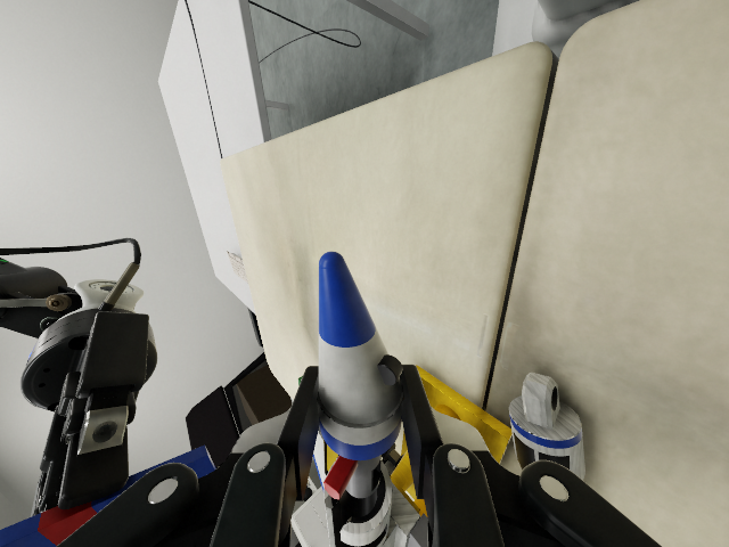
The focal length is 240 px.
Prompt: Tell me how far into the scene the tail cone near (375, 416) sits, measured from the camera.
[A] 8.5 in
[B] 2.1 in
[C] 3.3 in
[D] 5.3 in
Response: C

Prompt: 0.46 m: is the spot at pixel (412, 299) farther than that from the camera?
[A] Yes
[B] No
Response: B

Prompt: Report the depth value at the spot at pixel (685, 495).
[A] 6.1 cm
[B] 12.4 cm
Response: B

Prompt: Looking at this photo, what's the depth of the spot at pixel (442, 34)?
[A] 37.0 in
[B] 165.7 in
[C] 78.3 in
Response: A

